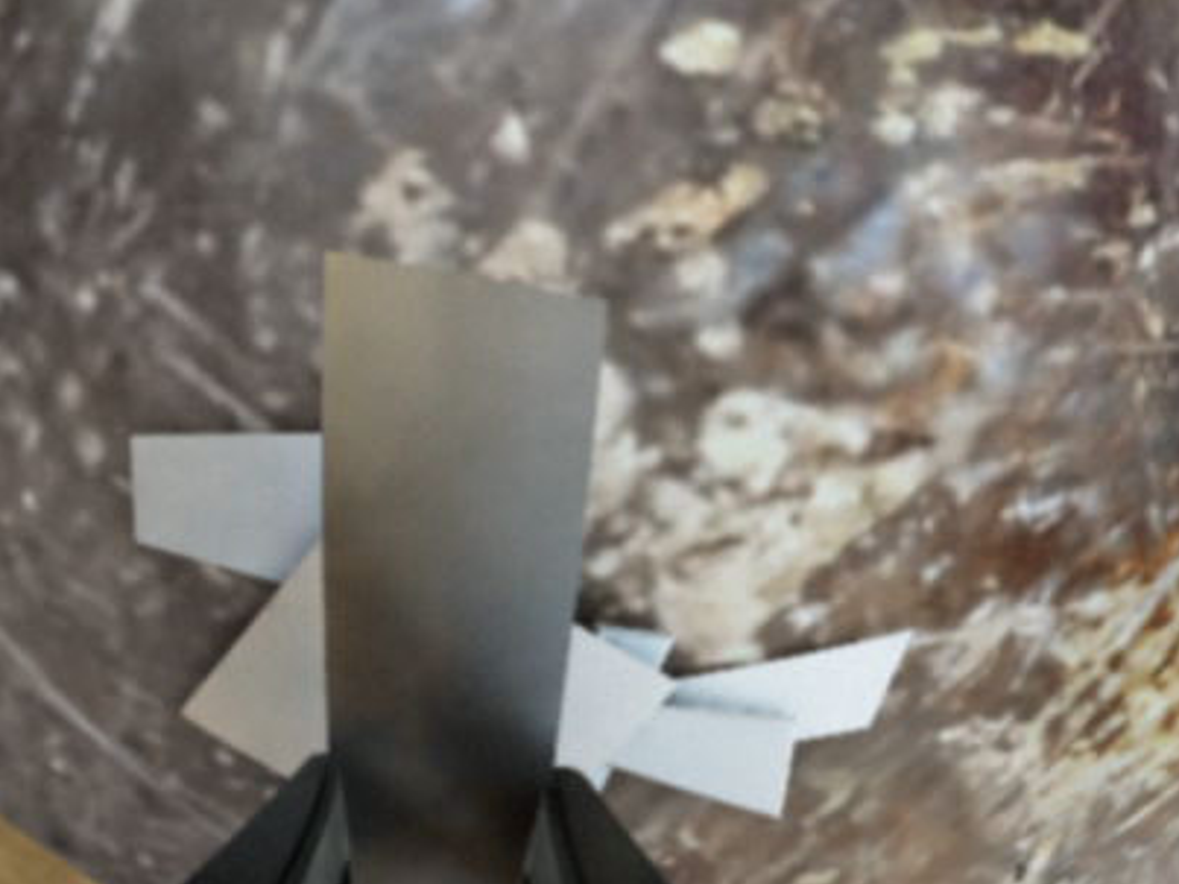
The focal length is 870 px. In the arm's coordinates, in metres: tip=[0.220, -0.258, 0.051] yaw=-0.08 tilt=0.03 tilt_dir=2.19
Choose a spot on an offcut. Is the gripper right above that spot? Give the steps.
Offcut: at (276, 525)
Going straight down, the gripper lands at: (457, 514)
Gap right in the image ≈ -0.035 m
Gap up in the image ≈ -0.004 m
Image right, in the arm's axes = (cos(yaw), sin(yaw)) = (cos(-0.08), sin(-0.08)) = (0.997, -0.080)
Image up, in the arm's axes = (-sin(yaw), cos(yaw)) = (0.080, 0.997)
Move = gap right · image right + gap up · image up = -0.035 · (0.997, -0.080) + (-0.004) · (0.080, 0.997) = (-0.035, -0.001) m
Goal = tip + move = (0.220, -0.258) + (-0.035, -0.001) = (0.185, -0.259) m
Distance to move = √((-0.035)² + (-0.001)²) = 0.035 m
Lined up (within 0.02 m)? 0.035 ≥ 0.02, so no
